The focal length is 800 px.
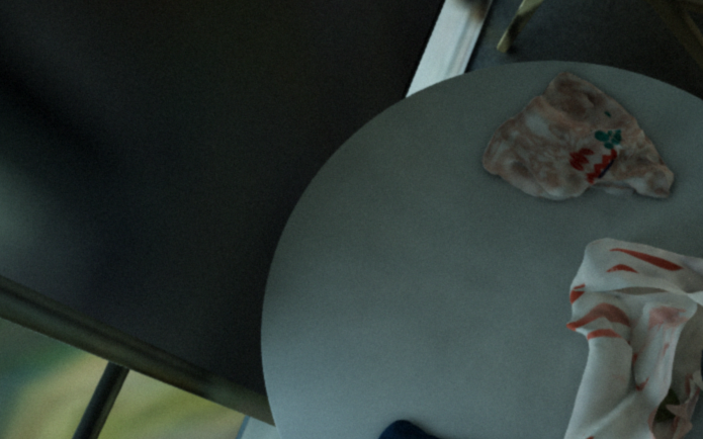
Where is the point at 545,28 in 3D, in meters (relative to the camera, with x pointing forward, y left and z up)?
(2.458, -0.594, 0.583)

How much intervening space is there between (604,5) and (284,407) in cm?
165.4

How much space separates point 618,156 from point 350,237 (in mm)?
511

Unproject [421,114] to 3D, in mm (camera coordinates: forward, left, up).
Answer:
(1606, -140, 209)

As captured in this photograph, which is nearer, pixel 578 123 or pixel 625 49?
pixel 578 123

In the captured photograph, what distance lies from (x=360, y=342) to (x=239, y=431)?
894 millimetres

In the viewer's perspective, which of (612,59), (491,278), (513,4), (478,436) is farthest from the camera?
(513,4)

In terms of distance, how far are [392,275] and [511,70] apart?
478 millimetres

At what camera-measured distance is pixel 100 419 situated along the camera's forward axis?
4.414 ft

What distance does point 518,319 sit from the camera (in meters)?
1.407

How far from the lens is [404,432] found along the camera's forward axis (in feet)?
4.446

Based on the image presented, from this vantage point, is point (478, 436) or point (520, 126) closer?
point (478, 436)

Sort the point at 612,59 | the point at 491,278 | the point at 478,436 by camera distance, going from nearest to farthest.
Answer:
1. the point at 478,436
2. the point at 491,278
3. the point at 612,59

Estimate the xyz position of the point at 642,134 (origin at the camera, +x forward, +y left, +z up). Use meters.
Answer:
(1.443, -0.524, 0.154)

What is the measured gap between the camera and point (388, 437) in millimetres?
1354

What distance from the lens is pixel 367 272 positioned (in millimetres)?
1508

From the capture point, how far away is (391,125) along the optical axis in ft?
5.293

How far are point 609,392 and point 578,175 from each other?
16.11 inches

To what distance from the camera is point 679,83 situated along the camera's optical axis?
2.284m

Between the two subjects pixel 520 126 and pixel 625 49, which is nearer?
pixel 520 126

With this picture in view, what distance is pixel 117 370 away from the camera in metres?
1.365

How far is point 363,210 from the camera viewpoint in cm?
155.8

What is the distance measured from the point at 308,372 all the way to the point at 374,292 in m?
0.191
